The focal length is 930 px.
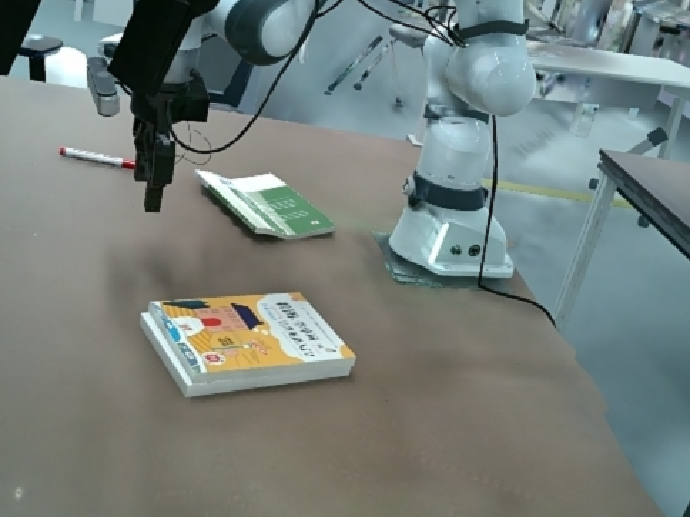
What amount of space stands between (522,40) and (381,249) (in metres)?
0.443

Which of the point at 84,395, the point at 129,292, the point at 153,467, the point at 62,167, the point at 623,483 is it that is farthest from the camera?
the point at 62,167

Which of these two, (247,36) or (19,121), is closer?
(247,36)

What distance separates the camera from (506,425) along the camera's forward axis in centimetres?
123.8

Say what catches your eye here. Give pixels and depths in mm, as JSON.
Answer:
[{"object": "whiteboard marker", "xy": [111, 160], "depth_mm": 1720}, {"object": "orange book", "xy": [234, 331], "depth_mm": 1235}, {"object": "white book", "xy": [204, 388], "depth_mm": 1142}, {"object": "green book", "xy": [274, 212], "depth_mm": 1674}]

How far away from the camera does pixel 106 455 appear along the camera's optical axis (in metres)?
1.009

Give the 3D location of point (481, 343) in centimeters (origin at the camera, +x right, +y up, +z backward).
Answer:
(20.7, -13.0, -142.5)

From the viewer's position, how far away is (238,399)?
3.791 ft

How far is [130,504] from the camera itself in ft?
3.116

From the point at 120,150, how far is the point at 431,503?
3.422 feet

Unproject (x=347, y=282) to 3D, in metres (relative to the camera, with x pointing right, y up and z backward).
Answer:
(0.003, -0.039, -1.511)

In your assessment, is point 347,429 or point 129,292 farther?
point 129,292

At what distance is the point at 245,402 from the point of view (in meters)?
1.154

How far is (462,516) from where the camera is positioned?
3.445 feet

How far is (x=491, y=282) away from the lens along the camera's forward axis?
163.0 centimetres

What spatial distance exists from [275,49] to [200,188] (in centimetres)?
59.4

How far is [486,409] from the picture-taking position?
49.67 inches

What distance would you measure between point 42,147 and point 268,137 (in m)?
0.522
